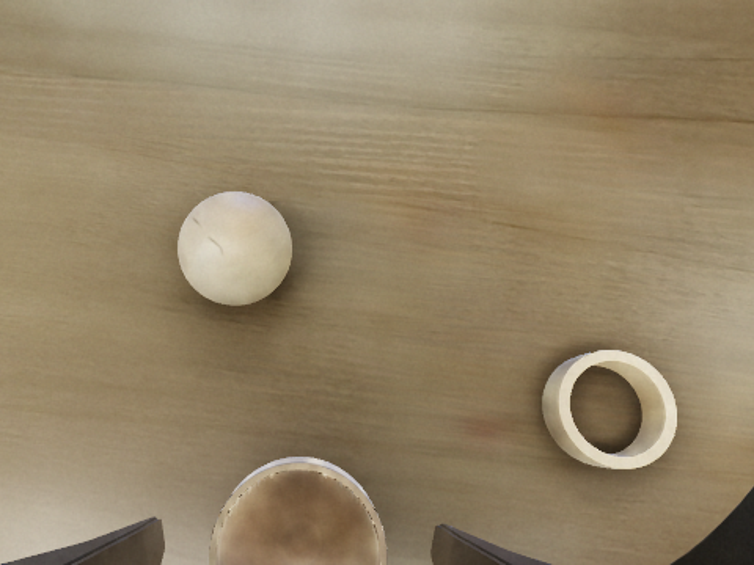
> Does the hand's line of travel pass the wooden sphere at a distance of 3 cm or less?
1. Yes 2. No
2
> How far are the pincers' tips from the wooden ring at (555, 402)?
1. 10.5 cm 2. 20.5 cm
1
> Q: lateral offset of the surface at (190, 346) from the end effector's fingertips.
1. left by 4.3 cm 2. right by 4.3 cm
1
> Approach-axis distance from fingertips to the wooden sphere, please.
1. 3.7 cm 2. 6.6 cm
2
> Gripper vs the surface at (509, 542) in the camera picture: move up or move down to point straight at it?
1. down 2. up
1
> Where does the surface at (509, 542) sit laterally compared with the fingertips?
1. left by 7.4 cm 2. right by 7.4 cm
2
